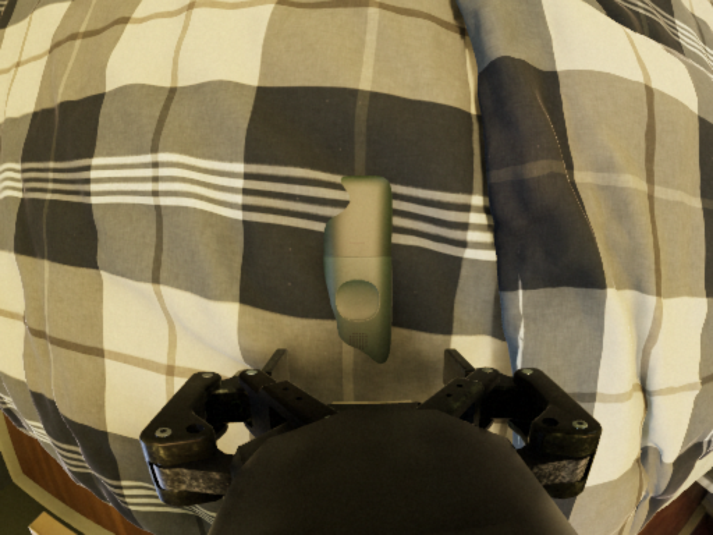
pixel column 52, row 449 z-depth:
0.254 meters.
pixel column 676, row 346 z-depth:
0.164 meters.
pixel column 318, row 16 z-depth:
0.193 meters.
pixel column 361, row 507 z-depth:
0.032 meters.
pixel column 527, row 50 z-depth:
0.172 meters.
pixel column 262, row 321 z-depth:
0.207 meters.
